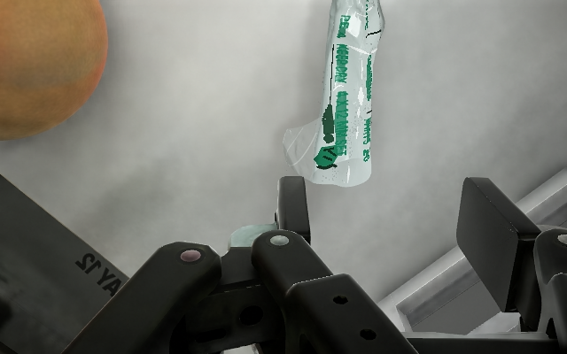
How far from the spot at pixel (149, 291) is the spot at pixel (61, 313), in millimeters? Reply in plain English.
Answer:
Straight-line distance, the spot at pixel (61, 313) to the spot at pixel (149, 291): 838 mm.
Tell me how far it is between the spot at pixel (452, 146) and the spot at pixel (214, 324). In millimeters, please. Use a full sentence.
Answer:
The actual distance between the spot at pixel (452, 146) and the spot at pixel (214, 324) is close to 180 mm.
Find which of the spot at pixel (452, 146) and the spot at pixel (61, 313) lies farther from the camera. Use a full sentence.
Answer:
When the spot at pixel (452, 146) and the spot at pixel (61, 313) are compared by camera distance, the farther is the spot at pixel (61, 313).
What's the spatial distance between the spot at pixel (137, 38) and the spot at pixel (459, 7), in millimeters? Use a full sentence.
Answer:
The 3D distance between the spot at pixel (137, 38) and the spot at pixel (459, 7) comes to 136 mm.
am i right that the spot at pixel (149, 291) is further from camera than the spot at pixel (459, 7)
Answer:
No
